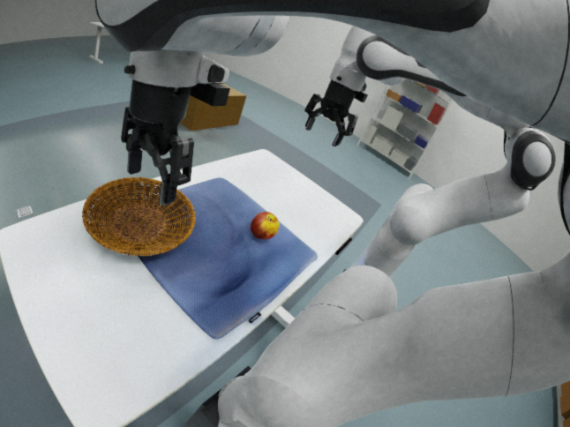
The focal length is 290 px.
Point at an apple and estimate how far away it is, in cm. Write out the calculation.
Location: (264, 230)
Endpoints: (254, 236), (275, 215)
Size in the image = √((275 − 254)² + (236 − 215)²) = 30 px
Actual size ≈ 7.9 cm
Distance from the camera = focal length × actual size / size in the image = 290 × 7.9 / 30 = 76.4 cm
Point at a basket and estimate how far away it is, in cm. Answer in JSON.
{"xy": [127, 218], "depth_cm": 70.4}
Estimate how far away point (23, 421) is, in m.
0.667
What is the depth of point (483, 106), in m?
0.423
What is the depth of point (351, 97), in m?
0.659
